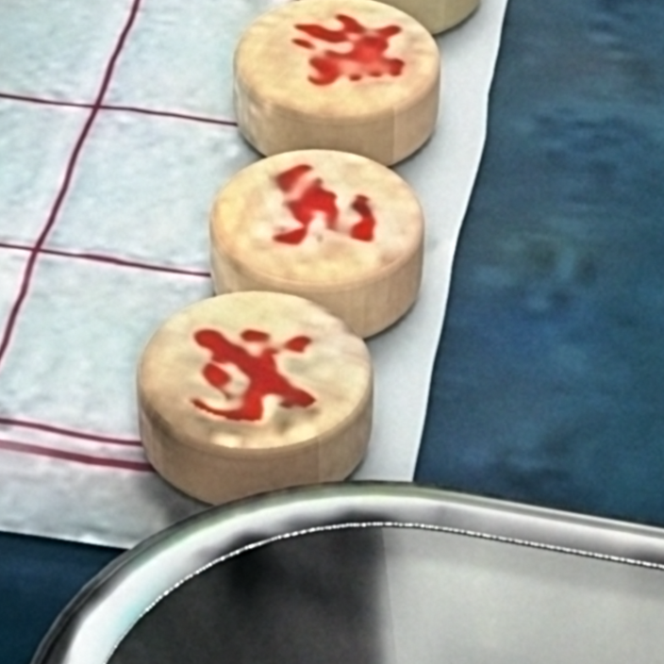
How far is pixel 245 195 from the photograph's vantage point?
29.8 cm

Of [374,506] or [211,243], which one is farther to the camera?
[211,243]

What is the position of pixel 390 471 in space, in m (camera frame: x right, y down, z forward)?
(0.006, 0.015, 0.280)

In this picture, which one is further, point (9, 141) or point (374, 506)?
point (9, 141)

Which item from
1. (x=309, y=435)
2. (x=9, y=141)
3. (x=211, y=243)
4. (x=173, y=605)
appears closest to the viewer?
(x=173, y=605)

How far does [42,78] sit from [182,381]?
0.07m

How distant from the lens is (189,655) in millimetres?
245

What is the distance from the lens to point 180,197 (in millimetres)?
314

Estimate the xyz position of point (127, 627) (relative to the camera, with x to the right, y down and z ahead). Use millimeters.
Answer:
(-19, 27, 240)

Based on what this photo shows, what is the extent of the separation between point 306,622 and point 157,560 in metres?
0.02

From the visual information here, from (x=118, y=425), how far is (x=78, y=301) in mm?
21

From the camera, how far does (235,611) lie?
9.75 inches

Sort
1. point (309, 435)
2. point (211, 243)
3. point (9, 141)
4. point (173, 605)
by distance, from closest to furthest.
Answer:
point (173, 605) → point (309, 435) → point (211, 243) → point (9, 141)

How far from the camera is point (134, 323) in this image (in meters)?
0.30

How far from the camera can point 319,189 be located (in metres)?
0.30

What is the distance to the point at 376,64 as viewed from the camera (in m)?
0.32

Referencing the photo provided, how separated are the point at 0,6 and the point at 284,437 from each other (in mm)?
98

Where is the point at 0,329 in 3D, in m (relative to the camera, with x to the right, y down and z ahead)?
(-0.037, 0.000, 0.296)

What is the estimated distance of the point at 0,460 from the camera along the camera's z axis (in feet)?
0.92

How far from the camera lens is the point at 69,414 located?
286mm

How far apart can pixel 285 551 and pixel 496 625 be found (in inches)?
0.84

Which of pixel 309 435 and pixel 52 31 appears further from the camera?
pixel 52 31
